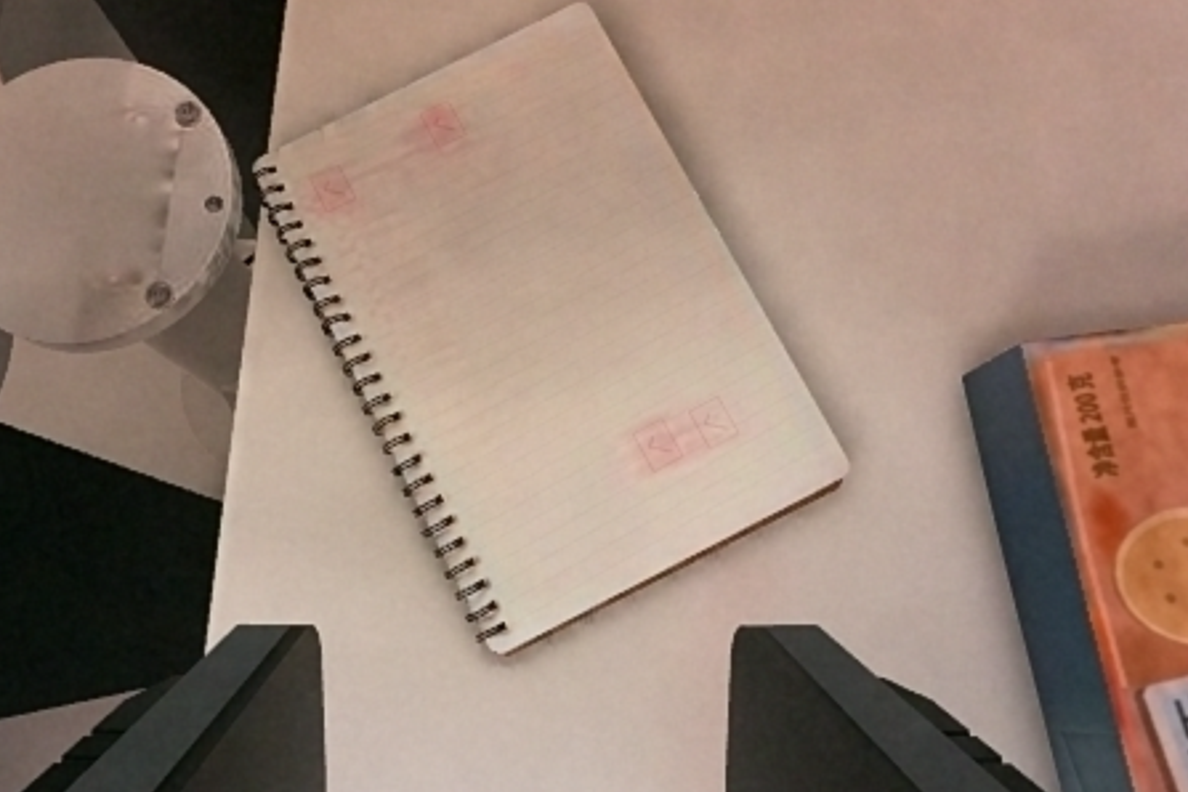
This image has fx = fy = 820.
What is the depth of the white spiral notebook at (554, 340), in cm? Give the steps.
Actual size: about 21.1 cm
Edges: (422, 80), (672, 570)
Size in the image = sqrt((672 - 422)^2 + (570 - 80)^2) = 550 px
Distance from the camera = focal length * actual size / size in the image = 820 * 21.1 / 550 = 31.5 cm
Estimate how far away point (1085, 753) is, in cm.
26.4
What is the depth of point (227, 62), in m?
0.68
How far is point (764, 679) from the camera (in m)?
0.07
